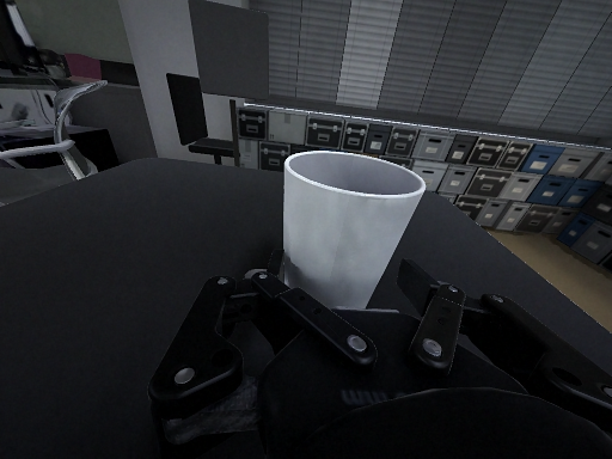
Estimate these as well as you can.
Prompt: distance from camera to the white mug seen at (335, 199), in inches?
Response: 3.9 inches

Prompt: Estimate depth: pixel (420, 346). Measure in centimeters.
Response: 6.9 centimeters

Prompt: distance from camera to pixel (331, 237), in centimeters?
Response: 11.2 centimeters

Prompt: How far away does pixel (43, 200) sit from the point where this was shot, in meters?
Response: 0.296 meters

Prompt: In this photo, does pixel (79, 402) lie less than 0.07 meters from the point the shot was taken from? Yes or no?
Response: no

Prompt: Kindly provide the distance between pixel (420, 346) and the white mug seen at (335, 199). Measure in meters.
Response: 0.064 meters

